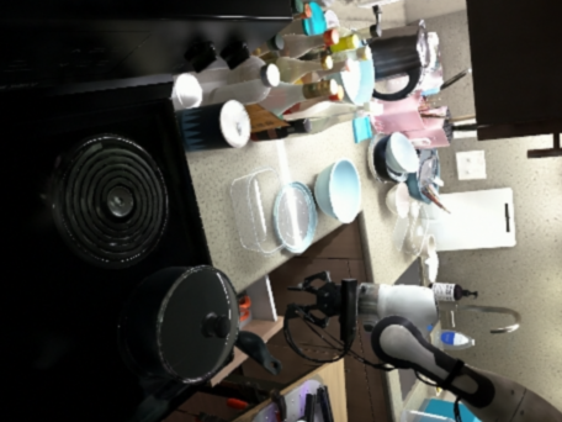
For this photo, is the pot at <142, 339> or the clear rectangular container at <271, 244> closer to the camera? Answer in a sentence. Checking the pot at <142, 339> against the clear rectangular container at <271, 244>, the one with less depth is the pot.
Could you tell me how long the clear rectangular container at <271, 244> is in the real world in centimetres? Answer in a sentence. The object referred to as the clear rectangular container at <271, 244> is roughly 20.1 centimeters long.
